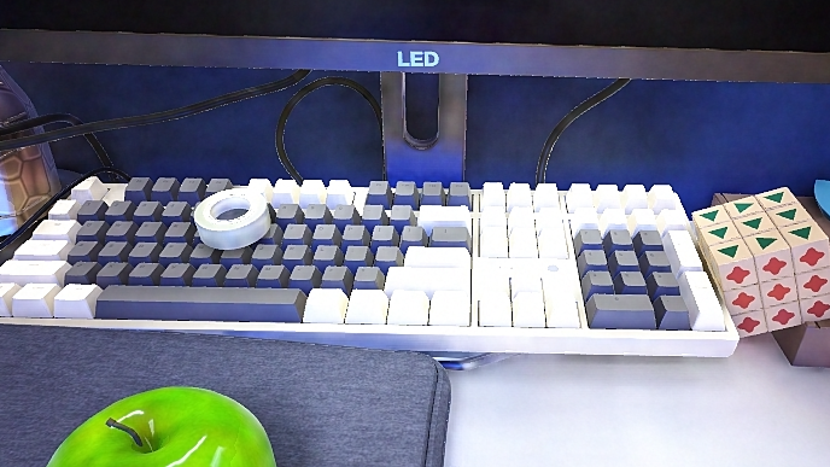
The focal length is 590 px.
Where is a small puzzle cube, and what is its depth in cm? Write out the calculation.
Position in the image: (754, 272)
Edge pixels: (751, 196), (787, 326)
Apparent size = sqrt((787 - 751)**2 + (326 - 196)**2) = 135 px
True size ~ 7.9 cm
Depth = focal length * true size / apparent size = 590 * 7.9 / 135 = 34.5 cm
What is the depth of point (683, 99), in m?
0.46
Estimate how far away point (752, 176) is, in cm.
48.5
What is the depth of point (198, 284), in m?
0.35
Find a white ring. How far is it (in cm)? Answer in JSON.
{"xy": [235, 219], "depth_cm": 36.7}
